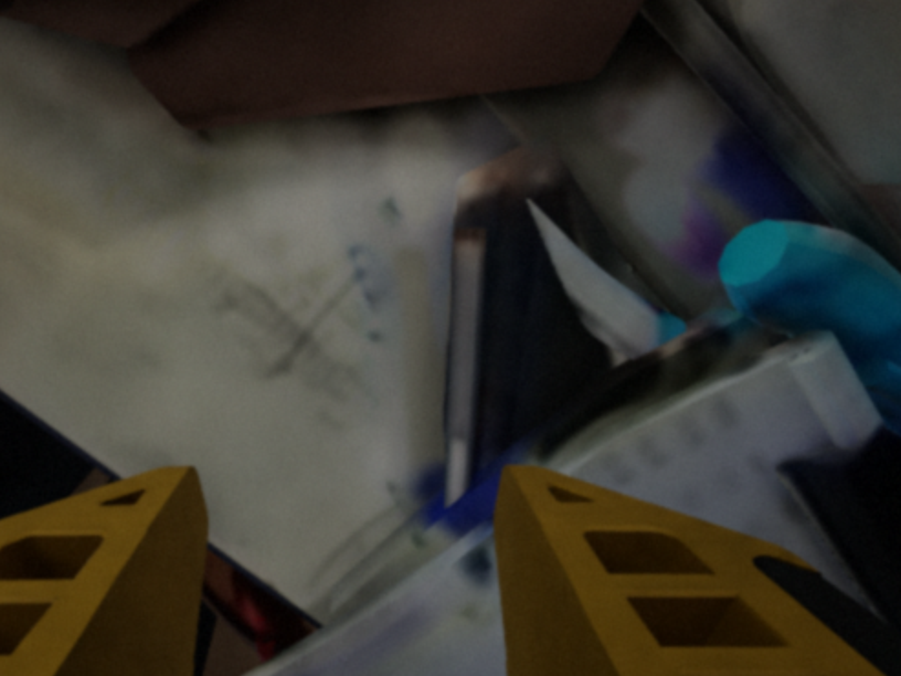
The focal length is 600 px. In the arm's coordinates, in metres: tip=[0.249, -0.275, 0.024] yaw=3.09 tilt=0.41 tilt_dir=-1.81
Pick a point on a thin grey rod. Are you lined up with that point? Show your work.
Thin grey rod: at (465, 296)
Going straight down, the gripper lands at: (337, 404)
Error right in the picture ≈ 0.026 m
Error up in the picture ≈ 0.024 m
Picture right, in the arm's axes = (cos(yaw), sin(yaw)) = (cos(3.09), sin(3.09)) = (-0.999, 0.052)
Picture up, in the arm's axes = (-sin(yaw), cos(yaw)) = (-0.052, -0.999)
Move = error right × picture right + error up × picture up = 0.026 × (-0.999, 0.052) + 0.024 × (-0.052, -0.999) = (-0.027, -0.023) m
Target = tip + move = (0.249, -0.275) + (-0.027, -0.023) = (0.222, -0.298) m
Length of the move = √((-0.027)² + (-0.023)²) = 0.035 m
Lined up (within 0.02 m)? 0.035 ≥ 0.02, so no
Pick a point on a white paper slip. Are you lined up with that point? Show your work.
White paper slip: at (646, 320)
Going straight down, the gripper lands at: (337, 404)
Error right in the picture ≈ 0.066 m
Error up in the picture ≈ 0.019 m
Picture right, in the arm's axes = (cos(yaw), sin(yaw)) = (cos(3.09), sin(3.09)) = (-0.999, 0.052)
Picture up, in the arm's axes = (-sin(yaw), cos(yaw)) = (-0.052, -0.999)
Move = error right × picture right + error up × picture up = 0.066 × (-0.999, 0.052) + 0.019 × (-0.052, -0.999) = (-0.067, -0.016) m
Target = tip + move = (0.249, -0.275) + (-0.067, -0.016) = (0.182, -0.291) m
Length of the move = √((-0.067)² + (-0.016)²) = 0.069 m
Lined up (within 0.02 m)? 0.069 ≥ 0.02, so no
